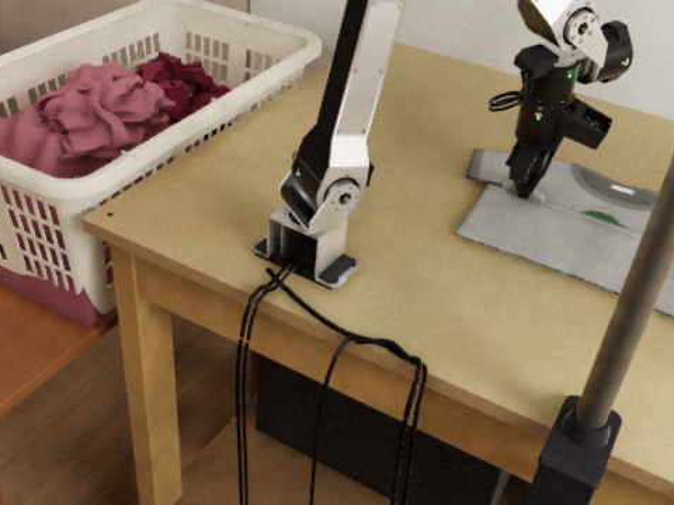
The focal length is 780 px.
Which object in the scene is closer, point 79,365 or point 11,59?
point 11,59

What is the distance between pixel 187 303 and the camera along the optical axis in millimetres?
939

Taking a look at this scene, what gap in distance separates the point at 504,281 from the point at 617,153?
0.40m

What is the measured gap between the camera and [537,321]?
83.9 cm

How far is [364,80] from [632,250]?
0.42m

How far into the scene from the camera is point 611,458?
70.1 centimetres

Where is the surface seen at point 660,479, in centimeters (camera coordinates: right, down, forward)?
(28.5, 19.9, 68.5)

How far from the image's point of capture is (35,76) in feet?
3.96

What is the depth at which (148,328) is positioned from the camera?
103.0cm

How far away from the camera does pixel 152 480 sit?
1201 mm

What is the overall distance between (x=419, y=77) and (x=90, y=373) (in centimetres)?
108.3

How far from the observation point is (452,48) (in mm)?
1548

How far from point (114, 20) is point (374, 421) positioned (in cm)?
80.2

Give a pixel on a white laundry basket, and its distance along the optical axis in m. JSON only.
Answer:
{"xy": [90, 270], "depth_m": 1.030}

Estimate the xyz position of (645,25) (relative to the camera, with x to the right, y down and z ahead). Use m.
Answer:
(0.534, -0.393, 1.349)

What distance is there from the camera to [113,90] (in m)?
1.08

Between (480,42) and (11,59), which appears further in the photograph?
(480,42)

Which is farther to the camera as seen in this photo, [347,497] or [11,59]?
[347,497]
